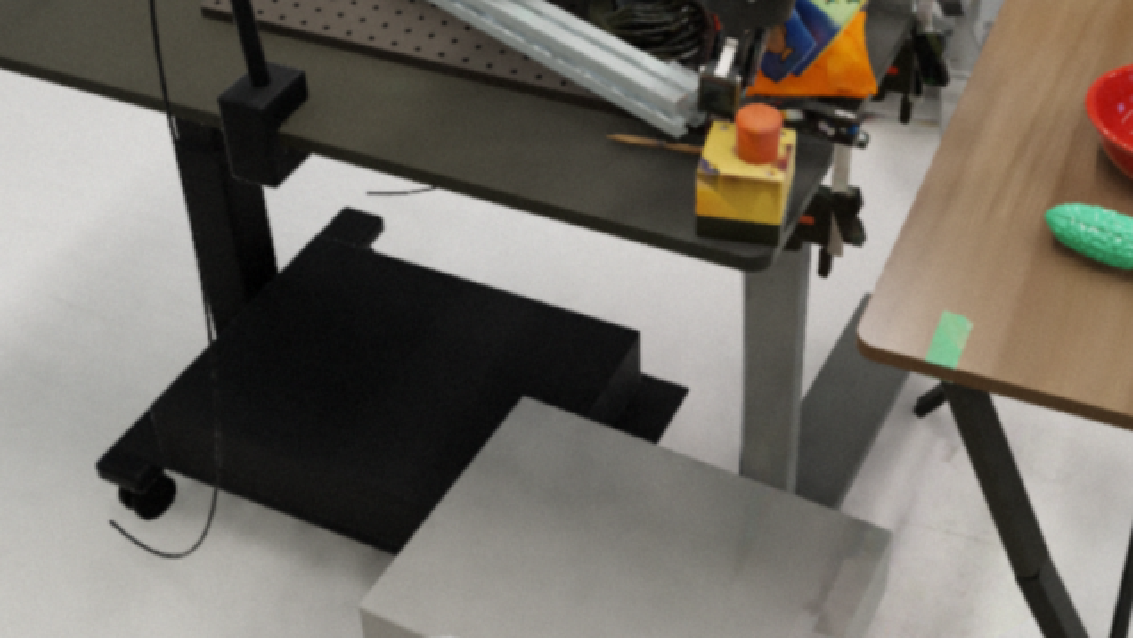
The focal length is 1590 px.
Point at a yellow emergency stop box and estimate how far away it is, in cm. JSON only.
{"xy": [758, 184], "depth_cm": 123.4}
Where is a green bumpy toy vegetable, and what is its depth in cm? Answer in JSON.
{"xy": [1110, 245], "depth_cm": 125.3}
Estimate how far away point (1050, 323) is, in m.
1.224
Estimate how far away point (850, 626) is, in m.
1.610
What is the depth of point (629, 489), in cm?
175.1
